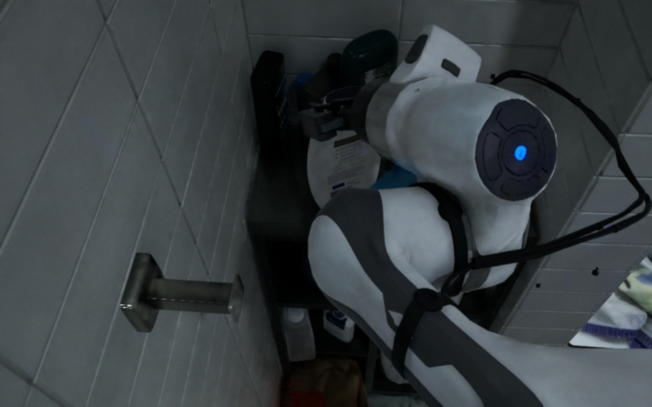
What's the depth of the black bottle at (274, 125) in this frame (inches)? Just the number. 33.9
Tell me how far into the scene the spot at pixel (517, 127) sits, measured from the camera. Give it in inches. Just the number. 15.3
How far back is the spot at pixel (279, 77) relative to the spot at pixel (560, 356), as seen by the camera (inches)? Just the number. 20.0
I'd like the distance from the camera to the spot at pixel (551, 135). Give it in inches. Just the number. 15.8
Could you estimate how far the spot at pixel (426, 198) is from the camera (inches)? Just the number. 17.7
How far does the camera sit from the spot at pixel (457, 135) (inches)? Just the number. 15.7
